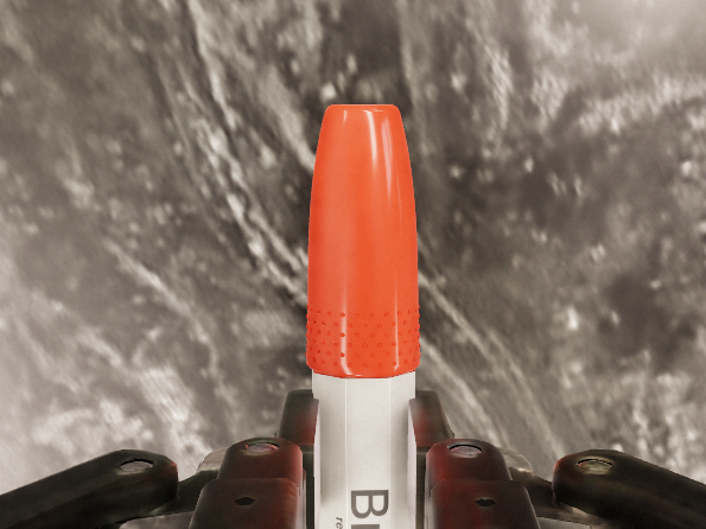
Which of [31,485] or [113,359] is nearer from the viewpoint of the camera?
[31,485]

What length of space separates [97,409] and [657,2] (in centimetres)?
16.4

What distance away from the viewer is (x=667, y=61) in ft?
0.650

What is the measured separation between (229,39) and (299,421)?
0.095 meters

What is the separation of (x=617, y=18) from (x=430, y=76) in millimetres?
45

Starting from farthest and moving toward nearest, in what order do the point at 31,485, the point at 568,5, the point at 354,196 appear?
the point at 568,5
the point at 354,196
the point at 31,485

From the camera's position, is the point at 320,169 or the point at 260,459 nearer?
the point at 260,459

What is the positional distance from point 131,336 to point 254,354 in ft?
0.099

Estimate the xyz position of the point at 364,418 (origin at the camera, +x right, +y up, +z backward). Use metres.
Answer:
(0.002, -0.029, -0.162)

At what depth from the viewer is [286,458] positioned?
0.125 meters

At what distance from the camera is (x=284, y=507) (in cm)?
9.8

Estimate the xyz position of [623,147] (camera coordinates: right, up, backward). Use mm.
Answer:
(63, 27, -201)

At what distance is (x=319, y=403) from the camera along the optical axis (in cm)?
16.5

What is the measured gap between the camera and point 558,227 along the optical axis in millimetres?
203

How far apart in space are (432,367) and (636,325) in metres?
0.050

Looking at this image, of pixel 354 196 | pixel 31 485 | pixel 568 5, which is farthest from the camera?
pixel 568 5

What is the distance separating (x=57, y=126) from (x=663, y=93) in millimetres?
142

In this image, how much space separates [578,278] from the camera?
205 millimetres

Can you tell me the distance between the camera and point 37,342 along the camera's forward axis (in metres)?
0.209

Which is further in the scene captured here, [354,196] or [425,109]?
[425,109]

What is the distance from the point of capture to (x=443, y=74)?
0.199m

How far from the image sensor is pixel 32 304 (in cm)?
20.8

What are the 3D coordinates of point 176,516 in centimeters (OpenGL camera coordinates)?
(-2.5, -3.5, -12.1)
